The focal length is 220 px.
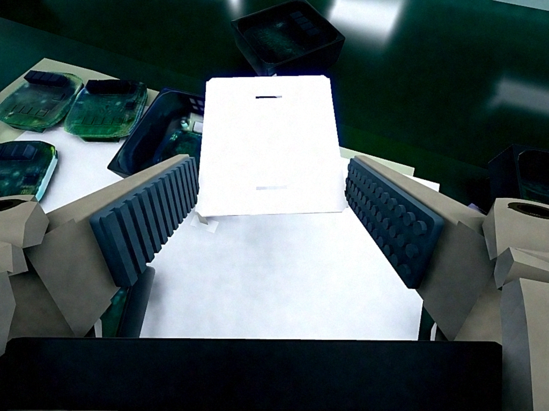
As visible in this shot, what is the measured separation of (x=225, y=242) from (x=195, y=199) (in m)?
0.110

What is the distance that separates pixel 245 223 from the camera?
20.2 cm

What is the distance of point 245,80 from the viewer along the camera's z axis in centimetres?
11.6

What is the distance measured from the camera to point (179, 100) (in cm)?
20.4

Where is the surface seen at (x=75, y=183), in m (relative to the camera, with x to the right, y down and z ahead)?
(-0.204, -0.023, 0.222)

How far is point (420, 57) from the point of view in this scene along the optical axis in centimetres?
28.2

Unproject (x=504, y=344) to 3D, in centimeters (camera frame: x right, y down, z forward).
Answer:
(1.9, 1.2, 1.8)

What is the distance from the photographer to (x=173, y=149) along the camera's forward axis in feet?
0.682

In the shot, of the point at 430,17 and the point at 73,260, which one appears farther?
the point at 430,17

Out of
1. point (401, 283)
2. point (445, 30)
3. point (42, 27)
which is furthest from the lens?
point (42, 27)

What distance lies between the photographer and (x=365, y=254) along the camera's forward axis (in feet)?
0.618

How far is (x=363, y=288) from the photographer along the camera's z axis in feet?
0.586

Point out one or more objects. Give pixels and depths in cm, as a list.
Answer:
- green board (36, 111): 24.2 cm
- white insert (308, 158): 10.2 cm

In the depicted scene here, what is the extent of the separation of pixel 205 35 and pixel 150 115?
0.203 metres

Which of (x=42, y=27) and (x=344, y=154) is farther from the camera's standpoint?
(x=42, y=27)

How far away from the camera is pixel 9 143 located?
0.748ft

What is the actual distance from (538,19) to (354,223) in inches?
16.57

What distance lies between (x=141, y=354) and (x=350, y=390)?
0.057ft
